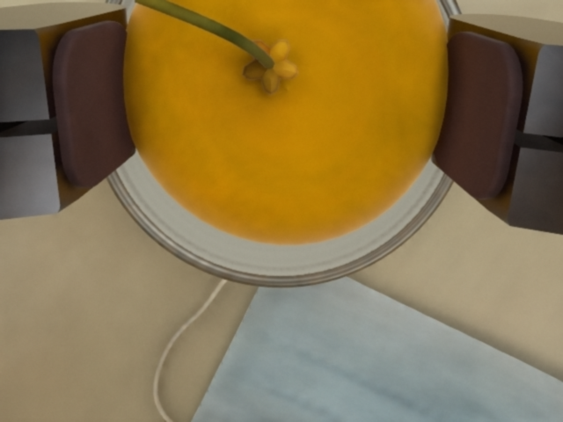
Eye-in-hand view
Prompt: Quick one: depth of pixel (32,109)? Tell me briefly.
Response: The camera is separated from pixel (32,109) by 0.106 m.

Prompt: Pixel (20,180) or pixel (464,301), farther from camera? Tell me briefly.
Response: From the camera's viewpoint, the farther of pixel (20,180) and pixel (464,301) is pixel (464,301).

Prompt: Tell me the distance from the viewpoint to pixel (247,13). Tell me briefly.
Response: In this image, the depth of pixel (247,13) is roughly 0.113 m.

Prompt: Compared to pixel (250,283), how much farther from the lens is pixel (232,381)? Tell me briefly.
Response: The depth gap between pixel (250,283) and the farther pixel (232,381) is 0.075 m.

